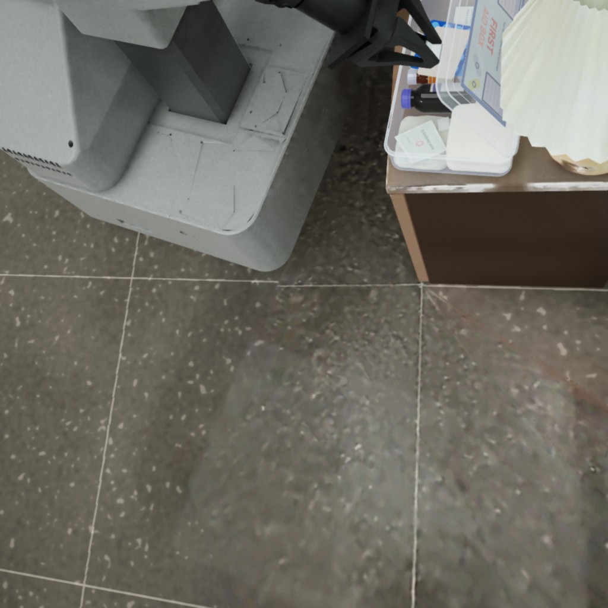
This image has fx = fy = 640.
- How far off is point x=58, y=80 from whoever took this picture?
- approx. 100.6 cm
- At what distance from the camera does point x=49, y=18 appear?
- approx. 98.1 cm
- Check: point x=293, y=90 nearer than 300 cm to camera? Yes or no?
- yes
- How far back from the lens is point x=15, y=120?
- approx. 106.7 cm
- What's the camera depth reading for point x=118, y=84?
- approx. 106.1 cm
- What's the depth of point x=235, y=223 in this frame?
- approx. 104.9 cm
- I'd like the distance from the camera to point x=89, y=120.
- approx. 103.5 cm
